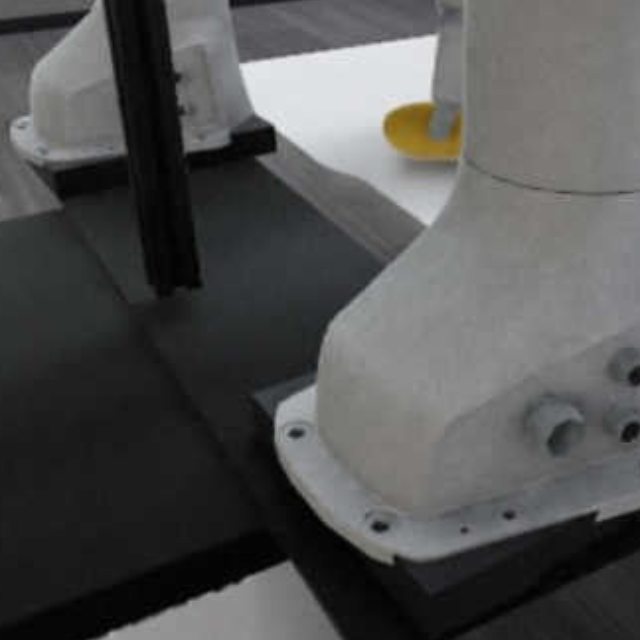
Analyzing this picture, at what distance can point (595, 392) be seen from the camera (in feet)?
1.388

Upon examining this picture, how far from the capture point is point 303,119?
3.440 feet

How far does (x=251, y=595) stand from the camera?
19.77 inches

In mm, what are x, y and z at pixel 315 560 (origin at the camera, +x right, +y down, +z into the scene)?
(-2, 110, 450)

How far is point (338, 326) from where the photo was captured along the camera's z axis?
46.1 cm

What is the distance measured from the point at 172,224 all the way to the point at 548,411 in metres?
0.319

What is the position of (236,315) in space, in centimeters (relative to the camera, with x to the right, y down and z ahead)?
(-5.5, -0.4, 65.0)

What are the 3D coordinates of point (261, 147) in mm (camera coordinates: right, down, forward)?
(-53, -161, 900)

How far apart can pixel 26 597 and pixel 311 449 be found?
0.143 metres

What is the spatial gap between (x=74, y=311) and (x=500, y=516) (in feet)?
1.223

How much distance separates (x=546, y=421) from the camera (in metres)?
0.400

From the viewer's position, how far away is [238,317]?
25.50 inches

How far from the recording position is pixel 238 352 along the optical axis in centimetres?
60.9

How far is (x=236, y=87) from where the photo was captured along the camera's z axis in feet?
2.948

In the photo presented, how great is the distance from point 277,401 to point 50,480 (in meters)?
0.126

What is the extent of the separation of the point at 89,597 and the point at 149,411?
0.457 ft

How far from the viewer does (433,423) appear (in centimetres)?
40.4

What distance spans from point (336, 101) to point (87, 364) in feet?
1.883
